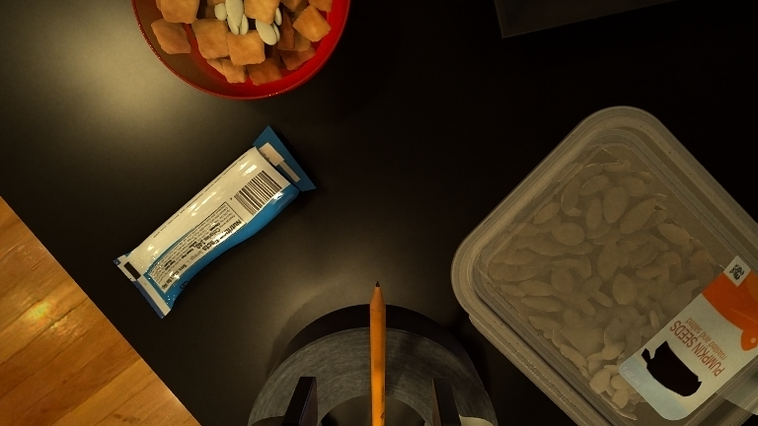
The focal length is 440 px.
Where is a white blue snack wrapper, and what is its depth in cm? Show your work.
Pixel: (171, 270)
Edges: (138, 287), (292, 156)
Span in pixels = sqrt((292 - 138)^2 + (287 - 156)^2) = 202 px
Physical span ≈ 14.1 cm
Distance = focal length * physical span / span in pixels = 440 * 14.1 / 202 = 30.7 cm
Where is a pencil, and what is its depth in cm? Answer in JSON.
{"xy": [379, 410], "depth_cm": 26.5}
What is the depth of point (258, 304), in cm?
30.8
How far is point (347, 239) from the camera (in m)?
0.303
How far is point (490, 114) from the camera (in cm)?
29.4
